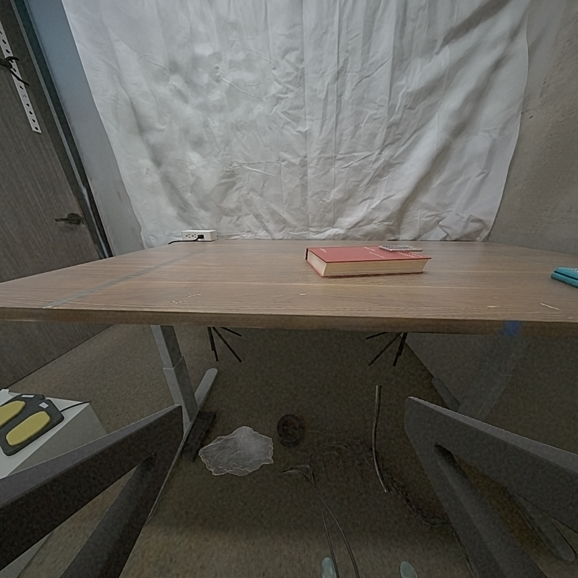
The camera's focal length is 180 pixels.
Input: If you measured straight from the grey crinkled sheet located at (245, 448) to the white power outlet box located at (199, 235) with a ruler, what would you get, in centimetres? Round it.
Output: about 96 centimetres
Input: Work out how far the red book located at (328, 257) is from the black rectangular block located at (193, 449). [centimetres] Round it.
Output: about 101 centimetres
Input: is the camera less than 200 centimetres away from the white power outlet box located at (199, 235)
Output: yes
